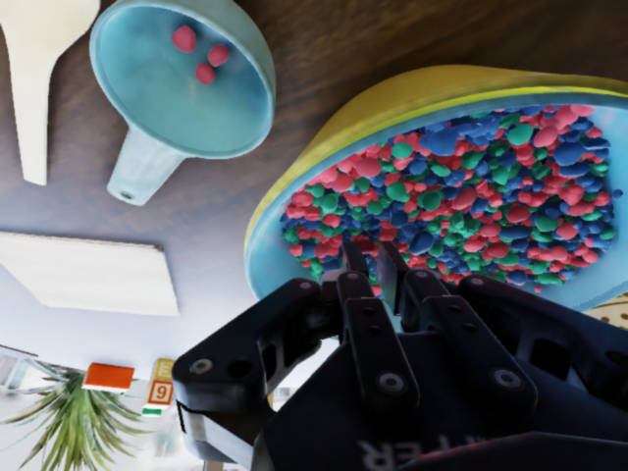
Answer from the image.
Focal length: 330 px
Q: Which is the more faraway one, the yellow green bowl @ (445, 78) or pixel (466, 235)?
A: pixel (466, 235)
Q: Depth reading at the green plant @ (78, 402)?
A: about 78.0 cm
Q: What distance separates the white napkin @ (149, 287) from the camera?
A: about 29.4 cm
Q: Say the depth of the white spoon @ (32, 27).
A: about 12.2 cm
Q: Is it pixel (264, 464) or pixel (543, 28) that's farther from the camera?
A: pixel (543, 28)
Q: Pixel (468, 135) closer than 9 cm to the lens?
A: nope
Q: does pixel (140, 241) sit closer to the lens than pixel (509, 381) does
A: nope
